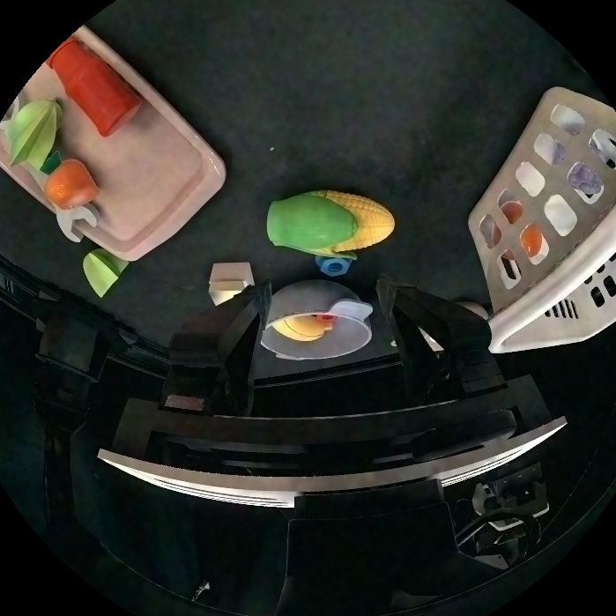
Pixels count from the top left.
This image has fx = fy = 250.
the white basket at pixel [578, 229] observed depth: 6.3 centimetres
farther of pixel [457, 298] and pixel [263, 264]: pixel [457, 298]
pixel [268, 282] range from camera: 14.0 centimetres
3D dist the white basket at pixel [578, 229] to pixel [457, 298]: 23.5 centimetres
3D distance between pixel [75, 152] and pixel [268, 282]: 17.9 centimetres
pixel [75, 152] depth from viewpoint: 9.4 centimetres
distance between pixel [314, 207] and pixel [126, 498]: 70.2 centimetres
